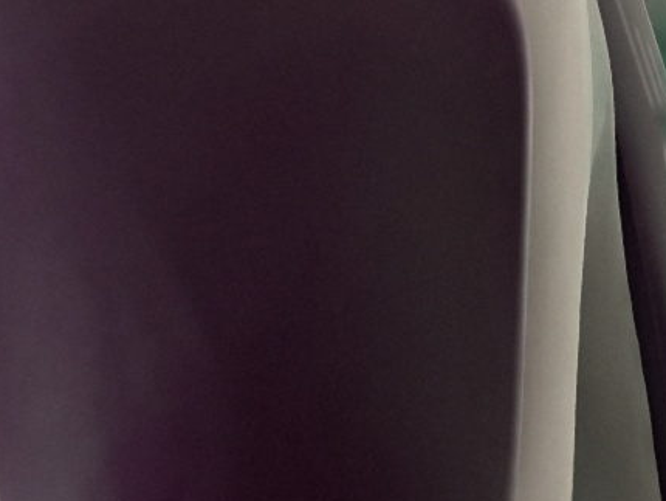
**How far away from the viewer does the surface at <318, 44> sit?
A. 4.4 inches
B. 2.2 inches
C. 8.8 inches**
B. 2.2 inches

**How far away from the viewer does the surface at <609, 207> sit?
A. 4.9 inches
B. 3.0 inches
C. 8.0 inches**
A. 4.9 inches

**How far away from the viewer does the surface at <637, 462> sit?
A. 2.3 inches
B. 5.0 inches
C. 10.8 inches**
B. 5.0 inches

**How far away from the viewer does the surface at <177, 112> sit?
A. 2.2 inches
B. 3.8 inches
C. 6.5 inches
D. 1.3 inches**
A. 2.2 inches

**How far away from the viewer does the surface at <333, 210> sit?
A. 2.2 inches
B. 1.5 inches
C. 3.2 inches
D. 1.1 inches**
A. 2.2 inches

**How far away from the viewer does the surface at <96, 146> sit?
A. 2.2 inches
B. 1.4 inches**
A. 2.2 inches

